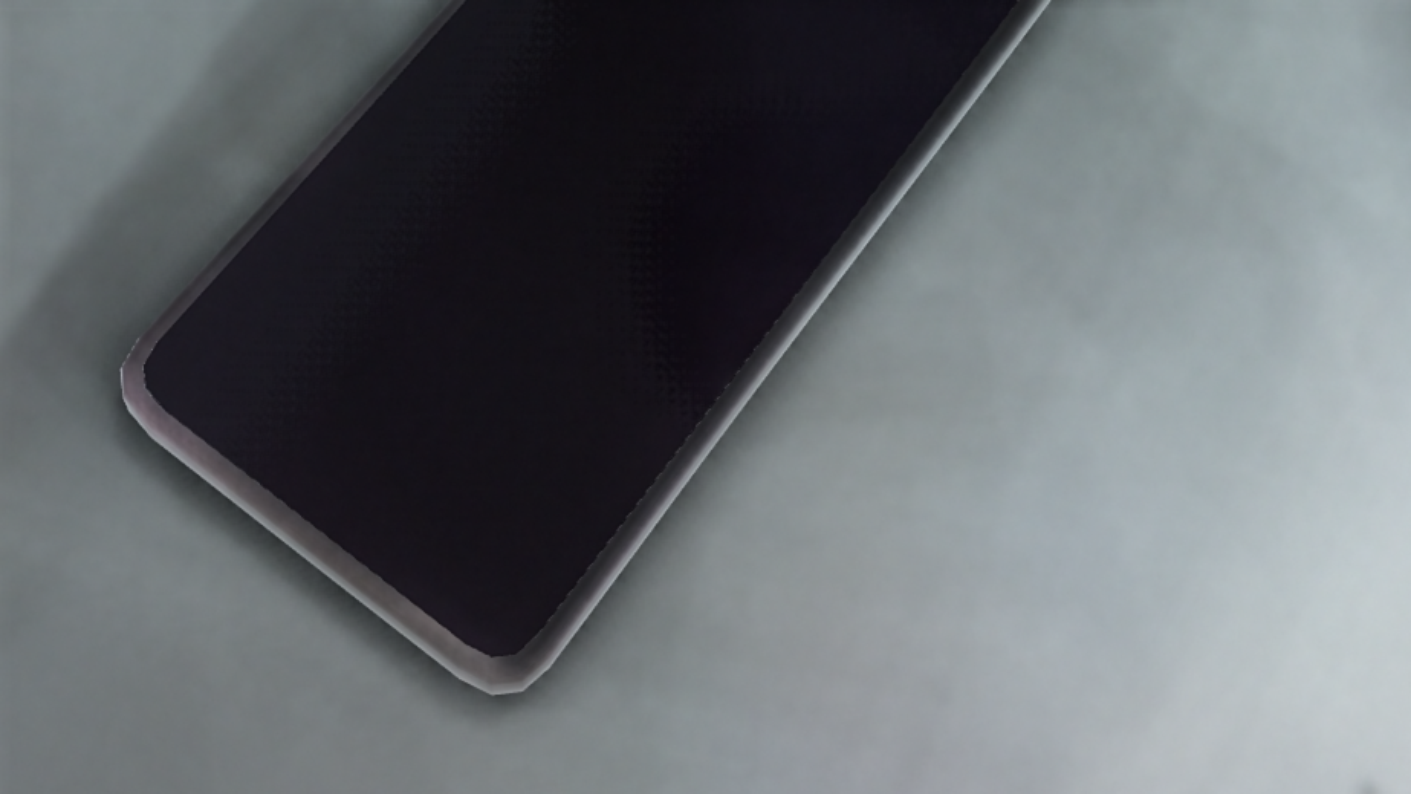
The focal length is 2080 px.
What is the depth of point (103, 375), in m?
0.296
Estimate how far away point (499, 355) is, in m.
0.294
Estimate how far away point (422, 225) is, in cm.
29.9
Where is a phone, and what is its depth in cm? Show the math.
Location: (523, 184)
Edge pixels: (390, 65), (779, 358)
Size in the image = sqrt((779 - 390)^2 + (358 - 65)^2) = 487 px
True size: about 7.2 cm
Distance = focal length * true size / size in the image = 2080 * 7.2 / 487 = 30.8 cm
